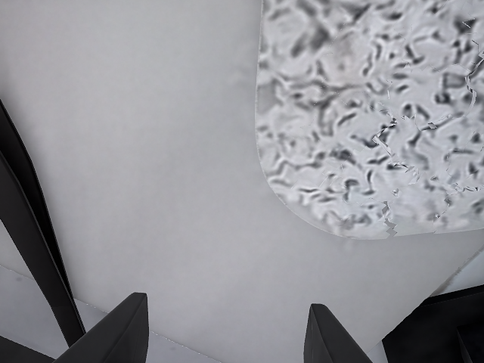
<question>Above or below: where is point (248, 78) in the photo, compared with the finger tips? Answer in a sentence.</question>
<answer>In the photo, point (248, 78) is above the finger tips.</answer>
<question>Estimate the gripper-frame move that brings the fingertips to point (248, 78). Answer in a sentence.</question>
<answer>The hand-frame displacement from the fingertips to point (248, 78) is 0.1 inches right, 1.4 inches up and 2.1 inches forward.</answer>
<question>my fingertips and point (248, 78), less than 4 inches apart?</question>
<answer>yes</answer>
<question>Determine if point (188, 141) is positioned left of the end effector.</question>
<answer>yes</answer>
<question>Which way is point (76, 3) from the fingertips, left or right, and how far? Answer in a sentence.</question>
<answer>Lining my fingers up with point (76, 3) takes a sideways move of 1.6 inches left.</answer>
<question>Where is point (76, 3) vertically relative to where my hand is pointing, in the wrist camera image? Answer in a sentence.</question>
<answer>The up/down offset of point (76, 3) from the tool axis, in the end effector's frame, is 2.2 inches up.</answer>
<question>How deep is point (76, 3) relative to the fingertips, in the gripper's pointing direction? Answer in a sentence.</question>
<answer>Along the gripper's pointing direction, point (76, 3) lies ahead of the fingertips by 2.0 inches.</answer>
